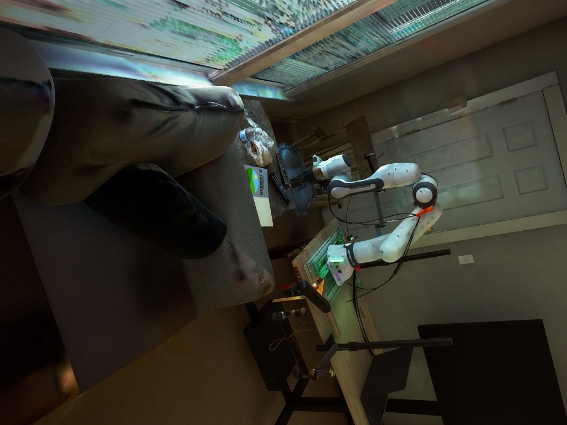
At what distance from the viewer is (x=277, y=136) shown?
344.0cm

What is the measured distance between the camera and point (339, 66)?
231.7cm

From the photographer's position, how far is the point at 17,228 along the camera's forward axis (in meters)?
1.082

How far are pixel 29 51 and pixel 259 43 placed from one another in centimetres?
100.3

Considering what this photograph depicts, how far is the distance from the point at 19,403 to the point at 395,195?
10.130 feet

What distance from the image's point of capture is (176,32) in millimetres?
1332

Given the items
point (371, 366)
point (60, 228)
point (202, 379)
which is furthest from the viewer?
point (371, 366)

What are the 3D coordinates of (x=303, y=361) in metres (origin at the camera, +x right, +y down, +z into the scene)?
(0.067, 0.506, 1.287)

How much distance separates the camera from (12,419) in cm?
96.9

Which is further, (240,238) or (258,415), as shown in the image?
(258,415)

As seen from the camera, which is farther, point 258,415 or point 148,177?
point 258,415

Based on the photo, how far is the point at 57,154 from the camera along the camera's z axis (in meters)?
0.965

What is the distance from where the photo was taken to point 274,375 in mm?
2302

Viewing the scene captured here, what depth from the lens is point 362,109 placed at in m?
3.479

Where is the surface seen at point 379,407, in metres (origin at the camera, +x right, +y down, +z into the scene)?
(0.547, 1.119, 2.174)

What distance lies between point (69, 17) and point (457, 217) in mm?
3087

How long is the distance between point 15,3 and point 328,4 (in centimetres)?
103.2
